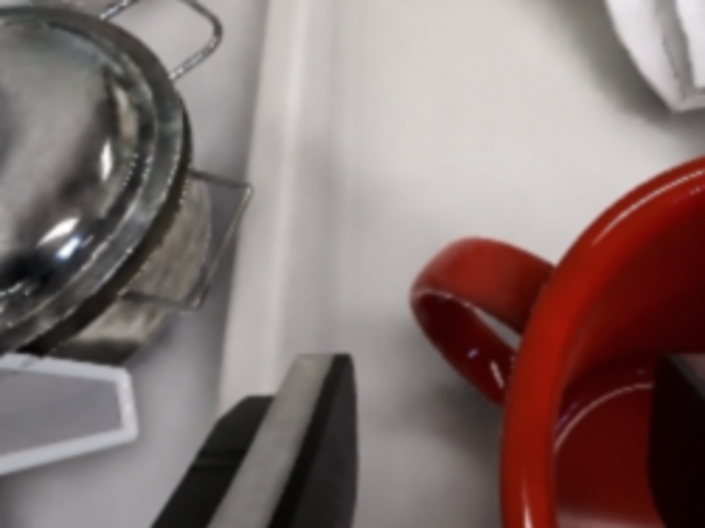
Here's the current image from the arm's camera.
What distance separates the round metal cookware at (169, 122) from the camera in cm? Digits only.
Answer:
14.6
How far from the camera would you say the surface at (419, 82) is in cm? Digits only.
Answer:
18.9
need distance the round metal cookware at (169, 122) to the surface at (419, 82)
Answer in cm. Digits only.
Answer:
8.2
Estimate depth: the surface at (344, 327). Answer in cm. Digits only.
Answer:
15.9
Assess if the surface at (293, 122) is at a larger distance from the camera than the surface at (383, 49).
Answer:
no
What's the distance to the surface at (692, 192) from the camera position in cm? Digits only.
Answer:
7.4
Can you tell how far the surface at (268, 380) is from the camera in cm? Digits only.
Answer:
13.1
